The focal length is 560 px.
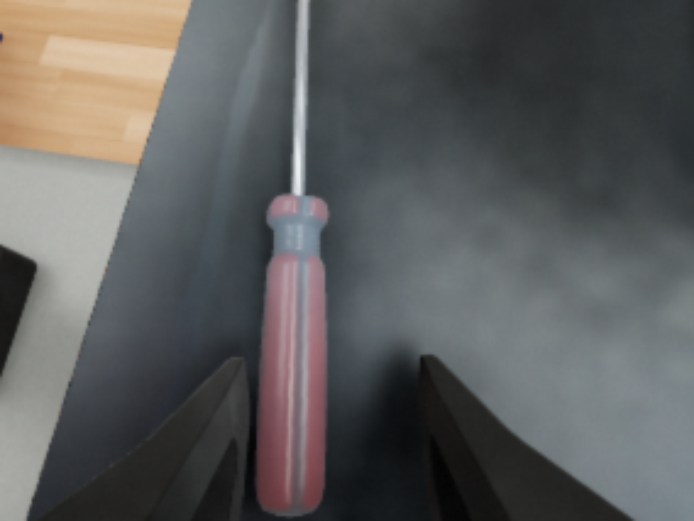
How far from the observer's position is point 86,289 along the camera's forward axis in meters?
0.681

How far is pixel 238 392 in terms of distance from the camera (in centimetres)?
10.6

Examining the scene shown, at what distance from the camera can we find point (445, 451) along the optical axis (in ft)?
0.299

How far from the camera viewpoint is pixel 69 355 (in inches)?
26.09

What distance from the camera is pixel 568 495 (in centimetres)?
6.7

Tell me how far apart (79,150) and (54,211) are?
274mm

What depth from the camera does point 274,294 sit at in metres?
0.116

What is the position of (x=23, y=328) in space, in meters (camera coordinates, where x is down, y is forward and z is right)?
(0.077, 0.669, -0.390)

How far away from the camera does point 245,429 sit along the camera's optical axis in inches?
4.45

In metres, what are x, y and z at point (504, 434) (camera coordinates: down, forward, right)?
(0.023, 0.080, 0.021)

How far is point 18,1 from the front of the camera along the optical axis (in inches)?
39.34
